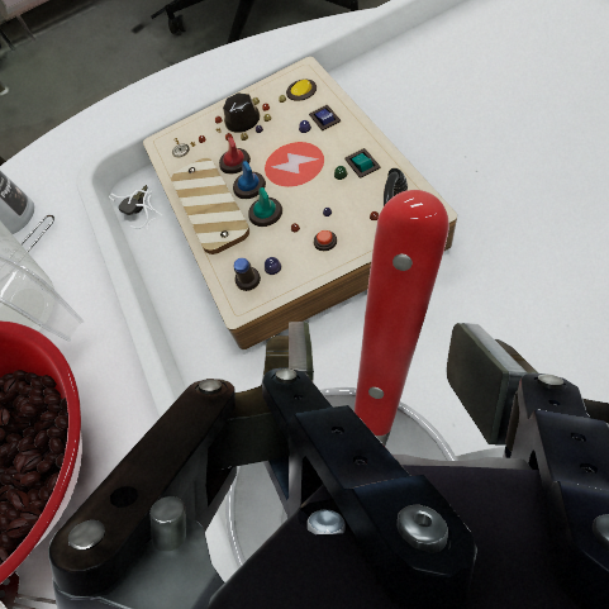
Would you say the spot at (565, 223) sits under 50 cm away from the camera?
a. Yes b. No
a
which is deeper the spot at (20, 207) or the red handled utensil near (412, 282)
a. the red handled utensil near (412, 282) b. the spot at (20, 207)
b
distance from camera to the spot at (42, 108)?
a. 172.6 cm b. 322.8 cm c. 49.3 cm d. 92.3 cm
a
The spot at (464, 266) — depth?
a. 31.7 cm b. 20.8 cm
a
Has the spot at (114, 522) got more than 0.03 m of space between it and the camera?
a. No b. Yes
b
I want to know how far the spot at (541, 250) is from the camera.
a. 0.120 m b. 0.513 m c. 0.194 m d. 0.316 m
d
